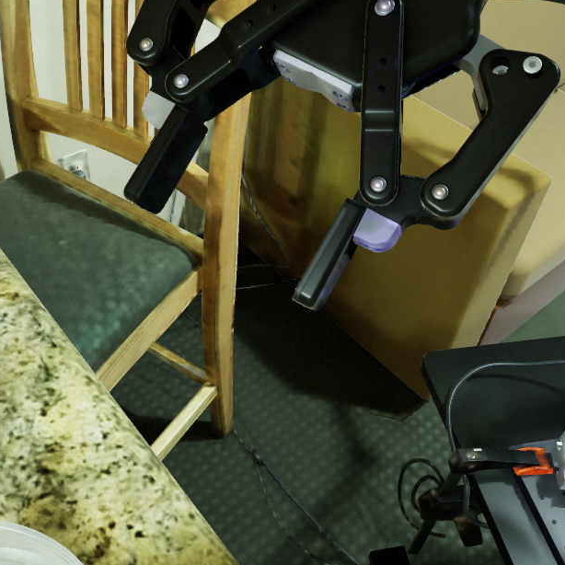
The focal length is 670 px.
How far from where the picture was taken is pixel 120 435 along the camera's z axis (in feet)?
1.489

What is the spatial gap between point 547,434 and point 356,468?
2.725 feet

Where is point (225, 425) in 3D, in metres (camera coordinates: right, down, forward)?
(-0.128, 0.320, 1.521)

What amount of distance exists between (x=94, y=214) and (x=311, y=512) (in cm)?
79.5

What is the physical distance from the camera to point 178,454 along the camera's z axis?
1522 mm

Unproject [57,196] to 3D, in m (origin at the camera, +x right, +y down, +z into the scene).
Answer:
(-0.382, -0.146, 1.122)

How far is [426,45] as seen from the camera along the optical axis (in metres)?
0.212

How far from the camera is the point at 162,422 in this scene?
1.573 meters

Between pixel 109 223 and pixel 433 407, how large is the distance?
38.13 inches

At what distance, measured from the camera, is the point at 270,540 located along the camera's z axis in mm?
1408

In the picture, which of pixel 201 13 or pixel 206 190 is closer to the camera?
pixel 201 13

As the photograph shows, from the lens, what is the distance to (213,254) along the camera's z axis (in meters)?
1.083

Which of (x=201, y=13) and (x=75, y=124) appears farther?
(x=75, y=124)

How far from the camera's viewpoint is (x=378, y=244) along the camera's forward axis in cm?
21.3

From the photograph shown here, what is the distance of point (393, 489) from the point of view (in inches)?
59.56

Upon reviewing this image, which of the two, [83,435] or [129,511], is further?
[83,435]

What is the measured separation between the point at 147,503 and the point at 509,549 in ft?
1.325
